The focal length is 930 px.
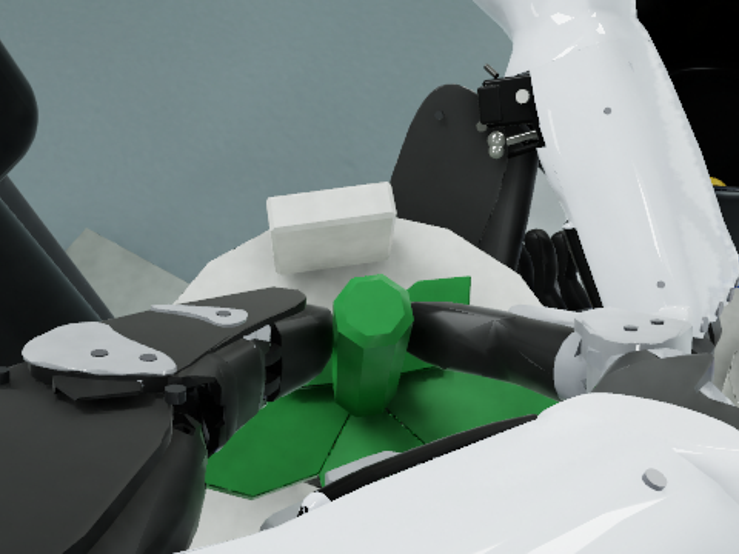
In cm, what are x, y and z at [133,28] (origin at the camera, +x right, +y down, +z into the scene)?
(-49.0, -51.6, 192.3)

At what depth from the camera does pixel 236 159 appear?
1.678 m

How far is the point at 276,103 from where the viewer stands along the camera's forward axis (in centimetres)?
173.7

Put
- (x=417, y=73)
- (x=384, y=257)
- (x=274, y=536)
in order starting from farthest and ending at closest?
1. (x=417, y=73)
2. (x=384, y=257)
3. (x=274, y=536)

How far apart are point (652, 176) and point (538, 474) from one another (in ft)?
0.606

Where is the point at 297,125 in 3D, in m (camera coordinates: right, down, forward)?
(-0.131, -0.276, 1.699)

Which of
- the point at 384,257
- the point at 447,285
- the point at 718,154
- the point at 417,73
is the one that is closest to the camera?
the point at 447,285

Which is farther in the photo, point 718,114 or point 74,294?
point 74,294

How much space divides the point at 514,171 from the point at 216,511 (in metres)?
0.130

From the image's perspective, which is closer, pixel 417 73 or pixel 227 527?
pixel 227 527

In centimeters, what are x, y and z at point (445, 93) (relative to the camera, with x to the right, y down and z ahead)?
(2.2, -5.3, 27.1)

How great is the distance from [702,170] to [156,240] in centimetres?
139.9

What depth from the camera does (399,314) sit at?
14.5 cm

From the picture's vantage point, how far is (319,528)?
72 mm

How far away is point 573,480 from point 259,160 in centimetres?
161.9

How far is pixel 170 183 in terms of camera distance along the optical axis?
1.671m

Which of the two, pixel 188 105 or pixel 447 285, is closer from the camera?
pixel 447 285

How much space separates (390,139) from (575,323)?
60.09 inches

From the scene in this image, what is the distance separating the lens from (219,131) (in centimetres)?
172.2

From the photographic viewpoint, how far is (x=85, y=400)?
0.379ft

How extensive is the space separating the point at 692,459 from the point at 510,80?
0.191 metres

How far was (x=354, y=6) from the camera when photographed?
184.8cm

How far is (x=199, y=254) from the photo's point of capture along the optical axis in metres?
1.573
